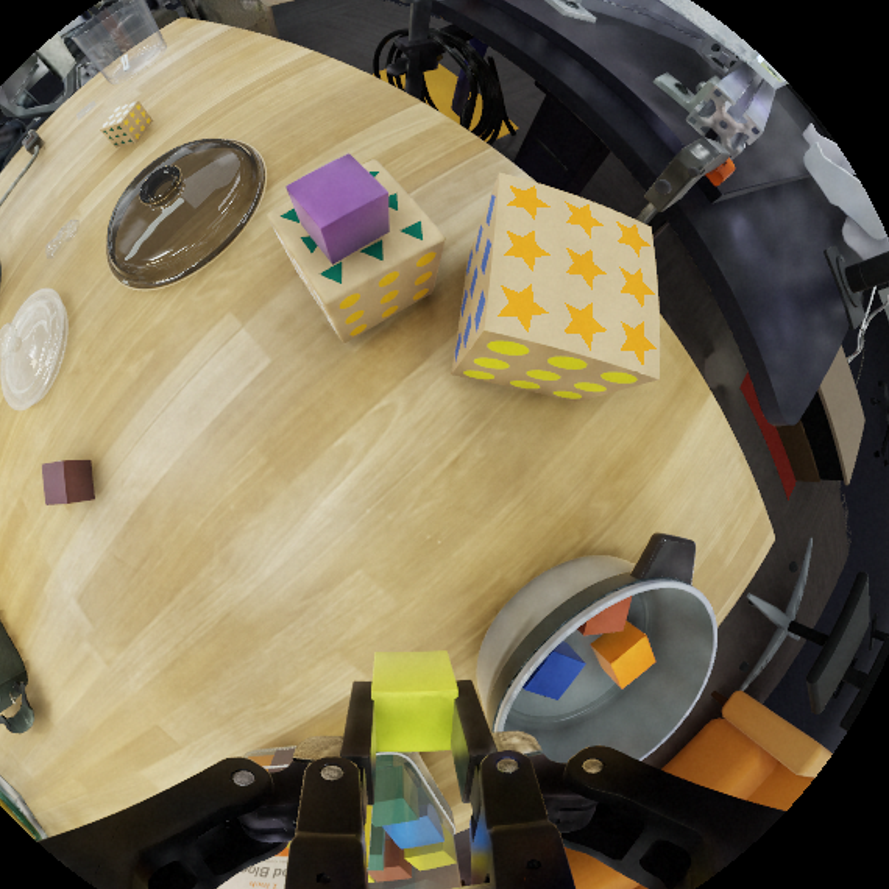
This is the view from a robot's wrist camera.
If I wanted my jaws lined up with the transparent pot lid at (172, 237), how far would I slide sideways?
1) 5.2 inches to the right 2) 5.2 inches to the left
2
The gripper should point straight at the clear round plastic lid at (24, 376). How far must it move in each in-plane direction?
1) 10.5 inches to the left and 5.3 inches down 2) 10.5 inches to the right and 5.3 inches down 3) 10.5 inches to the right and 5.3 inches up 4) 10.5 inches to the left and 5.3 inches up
4
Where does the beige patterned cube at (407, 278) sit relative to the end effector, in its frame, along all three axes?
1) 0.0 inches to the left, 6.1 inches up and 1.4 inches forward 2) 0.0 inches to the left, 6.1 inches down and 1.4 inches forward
1
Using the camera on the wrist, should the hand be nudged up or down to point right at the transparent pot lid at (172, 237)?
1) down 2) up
2
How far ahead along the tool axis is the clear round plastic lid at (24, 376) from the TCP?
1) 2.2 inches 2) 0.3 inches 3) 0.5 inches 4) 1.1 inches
1
